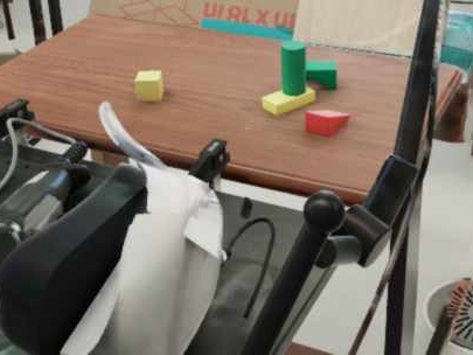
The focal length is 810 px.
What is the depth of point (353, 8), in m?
1.191
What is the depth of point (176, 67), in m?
1.106
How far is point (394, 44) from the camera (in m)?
1.161
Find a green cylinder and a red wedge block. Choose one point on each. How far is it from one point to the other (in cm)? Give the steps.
Green cylinder: at (292, 71), depth ~ 96.3 cm
Red wedge block: at (324, 119), depth ~ 90.7 cm
Gap across the image ~ 6.6 cm
Depth gap = 96.3 - 90.7 = 5.6 cm
Distance = sqrt(gap across the image**2 + depth gap**2) = sqrt(6.6**2 + 5.6**2) = 8.7 cm
